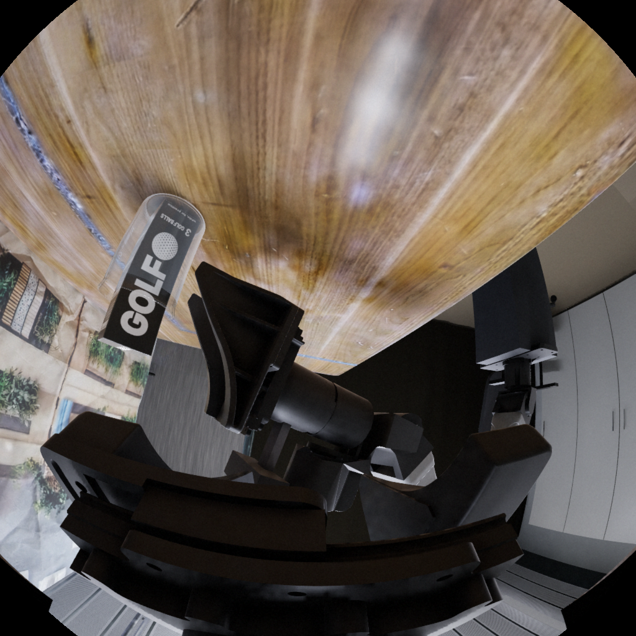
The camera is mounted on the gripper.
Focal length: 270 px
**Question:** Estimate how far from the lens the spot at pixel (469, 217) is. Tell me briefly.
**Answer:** That's 0.178 m.

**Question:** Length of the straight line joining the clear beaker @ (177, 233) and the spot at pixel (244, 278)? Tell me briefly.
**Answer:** I get 0.141 m.

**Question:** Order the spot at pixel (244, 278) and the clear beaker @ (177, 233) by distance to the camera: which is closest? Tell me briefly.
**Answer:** The nearer one is the clear beaker @ (177, 233).

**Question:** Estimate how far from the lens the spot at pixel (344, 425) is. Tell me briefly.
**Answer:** About 0.236 m from the camera.

